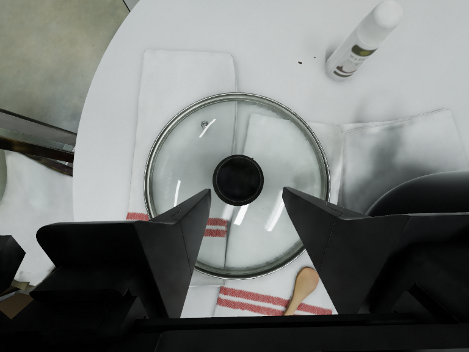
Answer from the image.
Prompt: Does the hand have to go higher or lower in its camera image to point at the small wooden spoon?
Response: Down.

Prompt: Along the approach axis, how far is the white salt shaker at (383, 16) ahead of the jaws?
Response: 9.0 cm.

Prompt: The white salt shaker — how much sideways and how much up or down to line up?
Response: Right 14.4 cm / up 15.5 cm.

